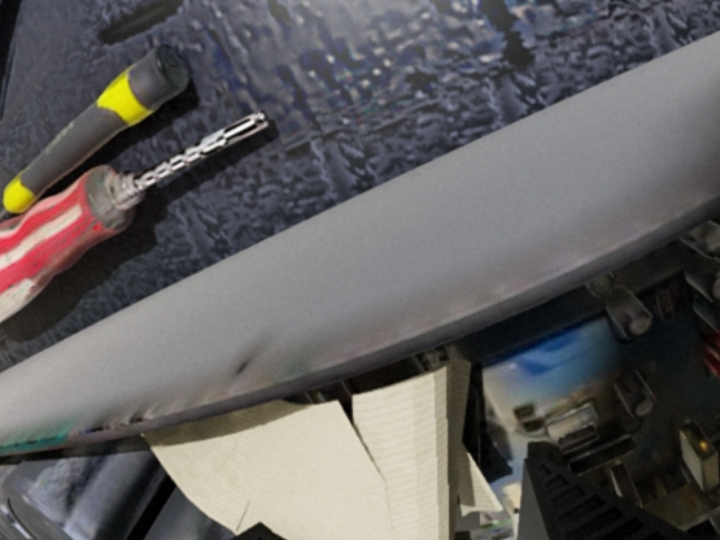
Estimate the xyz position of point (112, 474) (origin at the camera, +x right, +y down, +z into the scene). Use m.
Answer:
(-0.057, 0.048, 0.091)

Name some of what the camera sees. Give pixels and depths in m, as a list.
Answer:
- beige ribbon cable (340,514): 0.062 m

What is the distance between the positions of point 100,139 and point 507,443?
14.1 cm

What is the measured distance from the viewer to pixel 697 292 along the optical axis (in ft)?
0.285

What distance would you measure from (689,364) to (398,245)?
0.289ft

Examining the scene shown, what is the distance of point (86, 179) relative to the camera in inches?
4.63

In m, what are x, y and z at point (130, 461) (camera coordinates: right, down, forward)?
(-0.056, 0.047, 0.098)

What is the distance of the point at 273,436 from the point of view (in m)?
0.073

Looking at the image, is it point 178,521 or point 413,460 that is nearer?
point 413,460

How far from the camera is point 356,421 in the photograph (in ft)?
0.200

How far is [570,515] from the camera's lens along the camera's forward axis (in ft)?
0.224

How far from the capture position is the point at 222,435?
0.291 ft

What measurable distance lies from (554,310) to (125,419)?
0.083 meters

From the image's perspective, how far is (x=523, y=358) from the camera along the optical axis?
10.0 cm

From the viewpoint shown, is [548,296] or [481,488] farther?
[481,488]

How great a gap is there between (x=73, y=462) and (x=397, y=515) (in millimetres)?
74

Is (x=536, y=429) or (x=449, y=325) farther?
(x=536, y=429)

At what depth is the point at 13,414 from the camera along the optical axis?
7.8 centimetres
